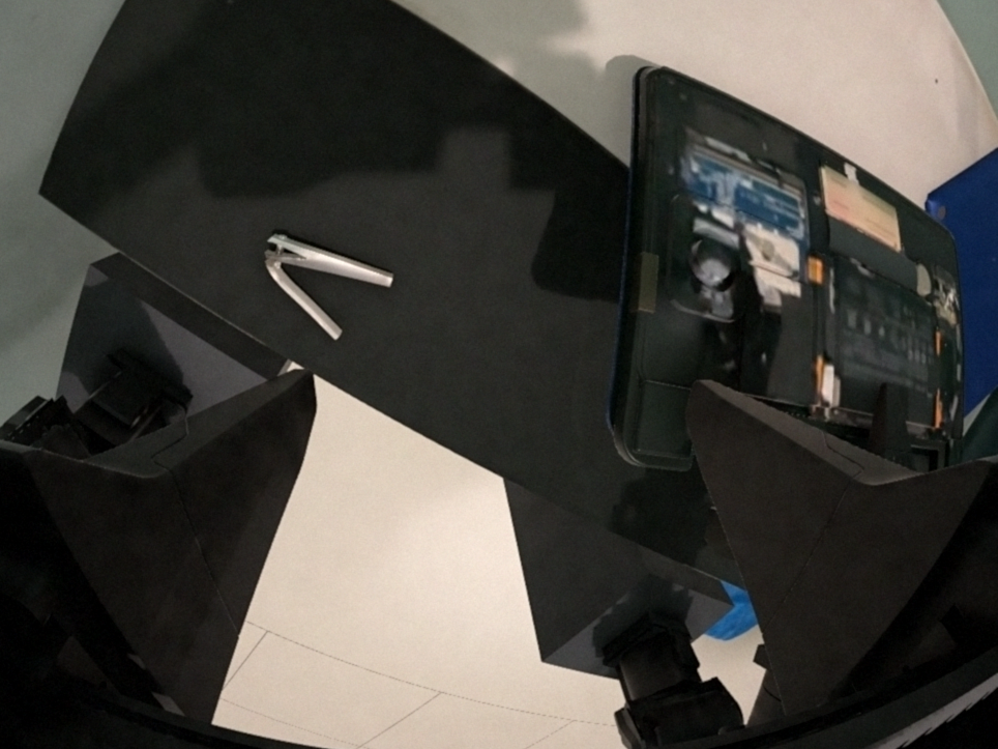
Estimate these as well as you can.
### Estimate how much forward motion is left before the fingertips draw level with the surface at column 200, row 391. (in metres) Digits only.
0.148

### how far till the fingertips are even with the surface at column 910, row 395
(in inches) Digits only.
2.8

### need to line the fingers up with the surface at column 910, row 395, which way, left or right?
right

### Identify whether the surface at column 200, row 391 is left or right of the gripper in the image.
left

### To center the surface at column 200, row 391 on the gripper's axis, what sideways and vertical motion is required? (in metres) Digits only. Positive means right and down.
-0.174, 0.085

